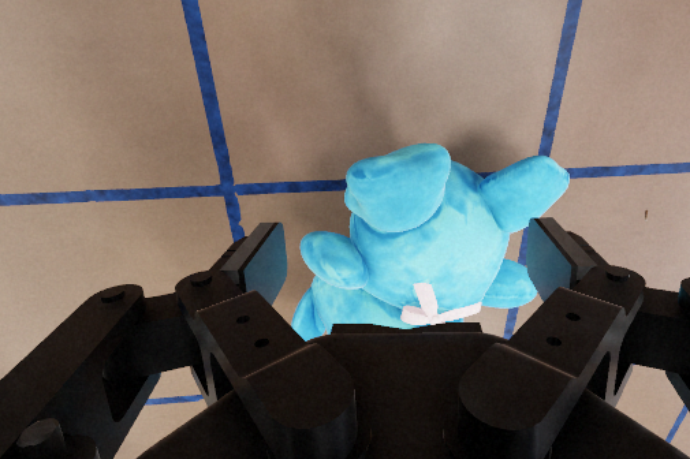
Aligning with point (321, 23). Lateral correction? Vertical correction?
52 mm left and 84 mm up
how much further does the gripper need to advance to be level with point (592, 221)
198 mm
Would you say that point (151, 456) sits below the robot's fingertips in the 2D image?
Yes
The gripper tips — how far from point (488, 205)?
123 mm
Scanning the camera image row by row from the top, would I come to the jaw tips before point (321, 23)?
No
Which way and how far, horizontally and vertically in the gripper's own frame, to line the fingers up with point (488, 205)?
53 mm right and 26 mm down
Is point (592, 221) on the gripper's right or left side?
Right
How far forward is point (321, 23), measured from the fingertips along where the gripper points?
138 mm
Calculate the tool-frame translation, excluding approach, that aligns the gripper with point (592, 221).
162 mm right and 73 mm down
